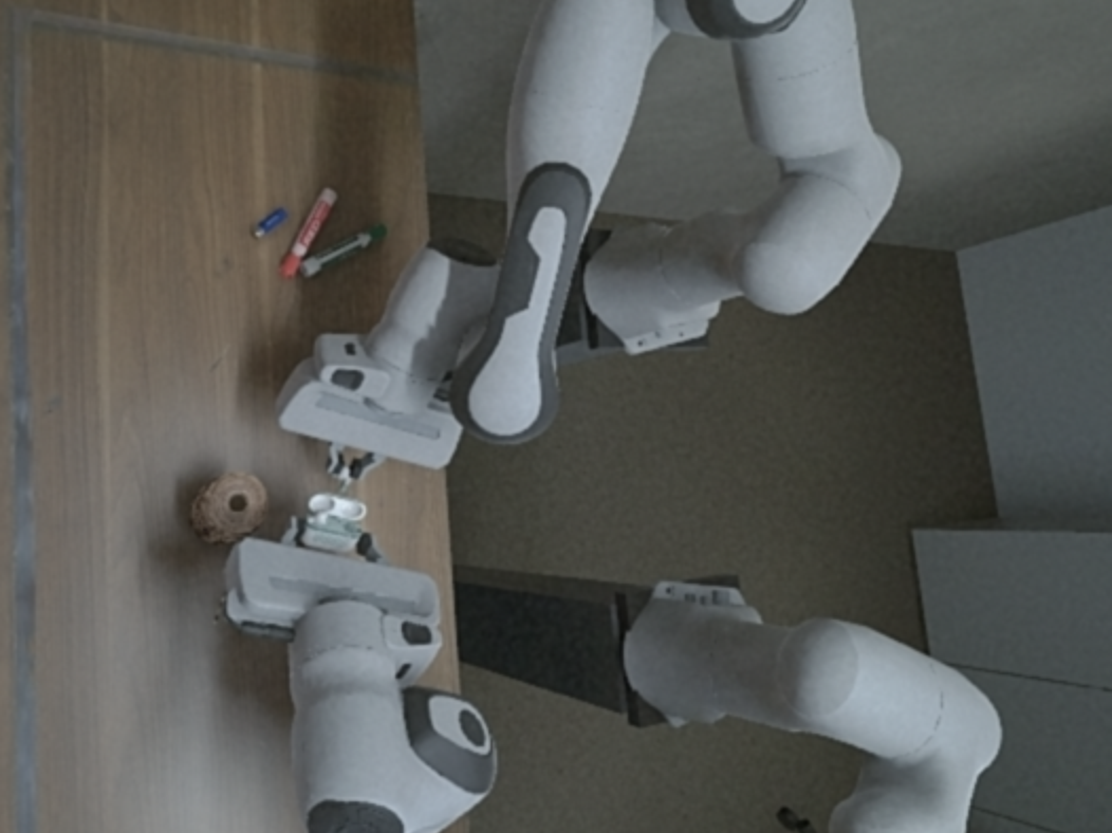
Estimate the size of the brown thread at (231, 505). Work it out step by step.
Physical span ≈ 8.6 cm
Endpoints: (201, 536), (257, 480)
Span in the image = √((257 - 201)² + (536 - 480)²) = 79 px
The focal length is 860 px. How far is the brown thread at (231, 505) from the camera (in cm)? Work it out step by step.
Depth = focal length · physical span / span in the image = 860 · 8.6 / 79 = 93.6 cm
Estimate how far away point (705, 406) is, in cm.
243.6
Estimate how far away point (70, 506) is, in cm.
86.7
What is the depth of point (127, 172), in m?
0.95
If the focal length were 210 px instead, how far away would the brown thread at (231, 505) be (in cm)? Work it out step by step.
Depth = focal length · physical span / span in the image = 210 · 8.6 / 79 = 22.9 cm
